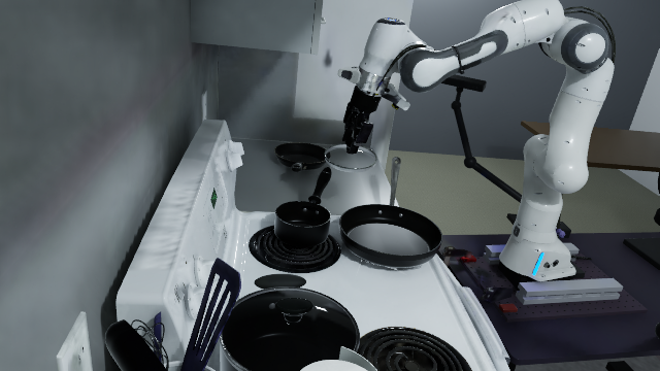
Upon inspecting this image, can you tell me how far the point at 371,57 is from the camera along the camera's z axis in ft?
4.043

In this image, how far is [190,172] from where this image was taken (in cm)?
95.9

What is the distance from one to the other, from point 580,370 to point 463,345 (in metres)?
1.658

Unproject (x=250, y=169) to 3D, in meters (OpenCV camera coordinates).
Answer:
(-0.272, -0.054, 1.713)

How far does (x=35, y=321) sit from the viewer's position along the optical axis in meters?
0.464

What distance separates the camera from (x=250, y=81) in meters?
1.899

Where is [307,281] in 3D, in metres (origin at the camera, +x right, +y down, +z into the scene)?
(-0.051, 0.223, 1.163)

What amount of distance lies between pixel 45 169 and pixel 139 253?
0.880ft

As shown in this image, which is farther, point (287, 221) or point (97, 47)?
point (287, 221)

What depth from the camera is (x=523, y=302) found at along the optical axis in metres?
1.433

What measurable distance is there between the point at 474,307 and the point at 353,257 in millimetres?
321

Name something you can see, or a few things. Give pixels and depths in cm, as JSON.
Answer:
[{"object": "large black pan", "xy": [376, 234], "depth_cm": 137.1}, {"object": "clear glass lid", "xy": [341, 155], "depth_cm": 138.2}, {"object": "dark purple slotted spatula", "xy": [228, 273], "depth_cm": 62.5}, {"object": "small black saucepan", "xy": [307, 229], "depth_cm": 124.3}]

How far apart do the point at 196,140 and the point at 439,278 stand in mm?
663

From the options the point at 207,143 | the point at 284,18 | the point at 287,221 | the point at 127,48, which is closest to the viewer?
the point at 127,48

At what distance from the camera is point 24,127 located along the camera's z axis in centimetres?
42.0

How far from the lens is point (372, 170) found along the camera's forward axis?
1827mm

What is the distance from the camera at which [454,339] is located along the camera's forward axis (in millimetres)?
1036

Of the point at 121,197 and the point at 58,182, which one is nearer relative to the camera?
the point at 58,182
